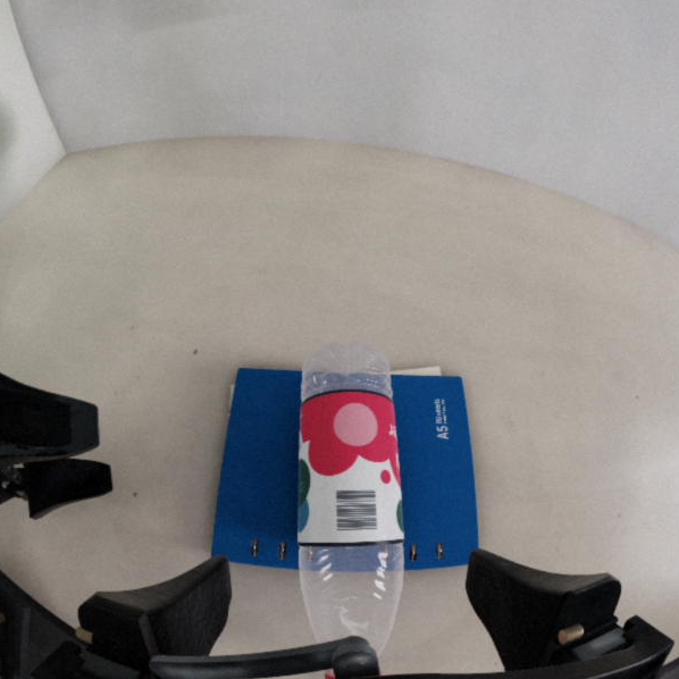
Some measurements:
The image puts the surface at 597,458 at a depth of 25.2 cm.
The distance between the lens and the water bottle at 354,518 is 15.8 cm.
The real-world distance between the surface at 192,562 and the water bottle at 354,518 is approximately 14.8 cm.
The image puts the surface at 545,434 at a depth of 26.5 cm.
The surface at 187,229 appears at a camera distance of 37.6 cm.
